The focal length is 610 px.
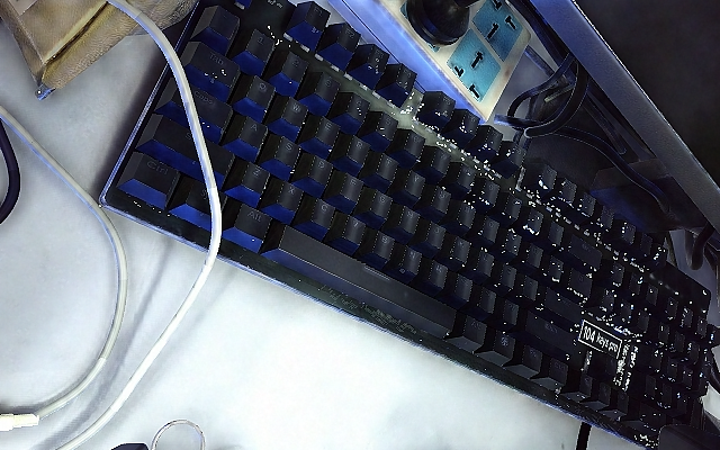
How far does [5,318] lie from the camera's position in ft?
0.831

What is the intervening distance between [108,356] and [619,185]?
359 mm

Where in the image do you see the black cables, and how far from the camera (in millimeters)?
(7,151), 257 millimeters

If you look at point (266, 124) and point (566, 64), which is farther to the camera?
point (566, 64)

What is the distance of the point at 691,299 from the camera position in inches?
18.45

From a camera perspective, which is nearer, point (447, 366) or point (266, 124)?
point (266, 124)

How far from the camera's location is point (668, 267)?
0.457 metres

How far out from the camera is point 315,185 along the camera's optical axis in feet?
0.988

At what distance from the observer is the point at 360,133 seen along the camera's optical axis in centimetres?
32.1

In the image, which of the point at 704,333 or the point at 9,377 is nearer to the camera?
the point at 9,377

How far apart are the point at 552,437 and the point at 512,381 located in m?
0.084

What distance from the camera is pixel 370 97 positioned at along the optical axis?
0.334 metres

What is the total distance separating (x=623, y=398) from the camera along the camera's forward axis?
40.4 centimetres

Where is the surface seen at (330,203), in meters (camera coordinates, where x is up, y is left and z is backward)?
(0.011, 0.015, -0.311)

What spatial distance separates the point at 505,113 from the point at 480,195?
0.378ft

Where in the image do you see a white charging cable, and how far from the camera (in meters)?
(75, 441), 0.253 meters

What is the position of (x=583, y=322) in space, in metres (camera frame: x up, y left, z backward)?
(-0.064, -0.148, -0.407)

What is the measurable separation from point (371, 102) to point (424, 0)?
63mm

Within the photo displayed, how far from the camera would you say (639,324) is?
41.3 cm

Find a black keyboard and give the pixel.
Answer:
(426, 192)
